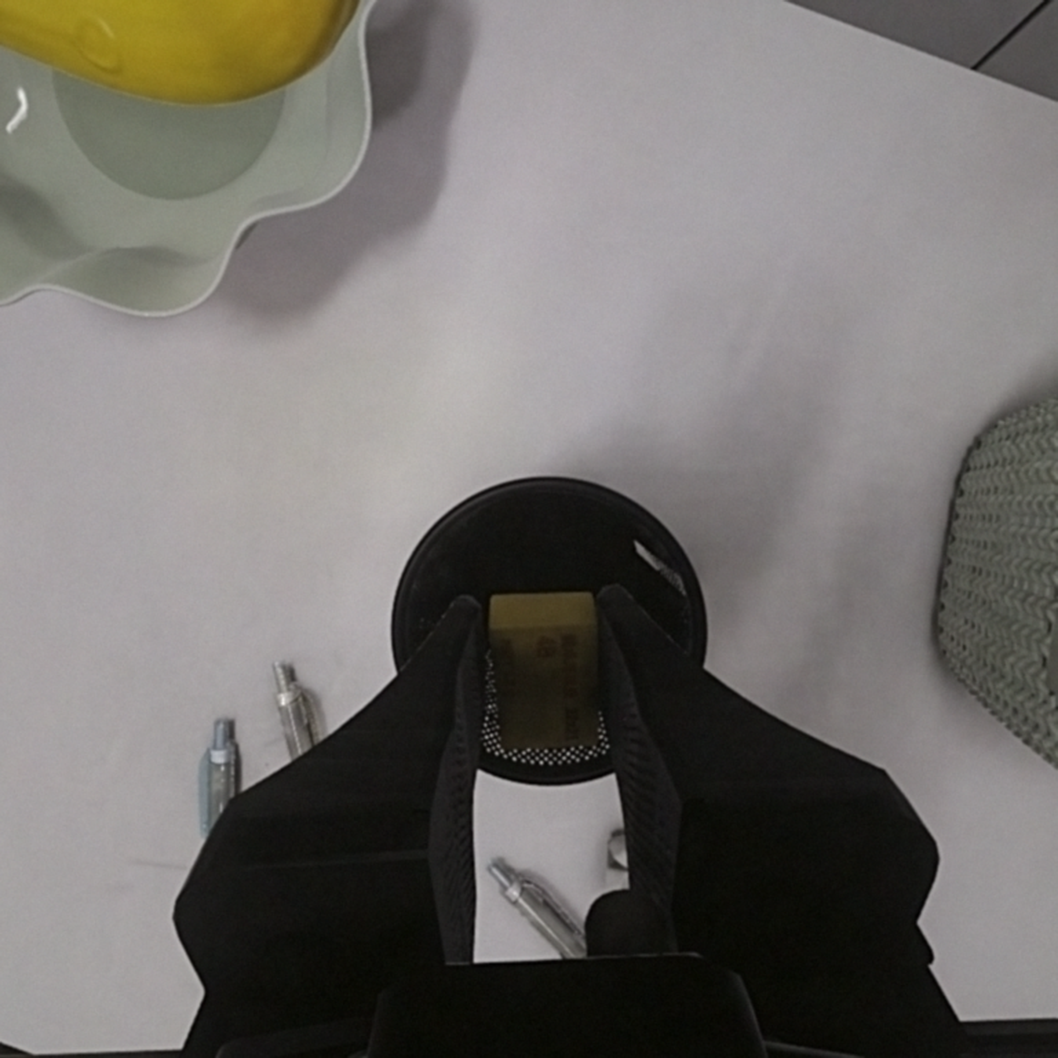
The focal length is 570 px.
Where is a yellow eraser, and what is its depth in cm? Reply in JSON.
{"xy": [554, 631], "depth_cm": 10.8}
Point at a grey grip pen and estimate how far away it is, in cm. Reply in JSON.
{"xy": [548, 930], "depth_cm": 25.6}
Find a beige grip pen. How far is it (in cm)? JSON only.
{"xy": [288, 692], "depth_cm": 25.0}
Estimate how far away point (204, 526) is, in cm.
25.4
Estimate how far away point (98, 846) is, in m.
0.272
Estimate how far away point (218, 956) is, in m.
0.054
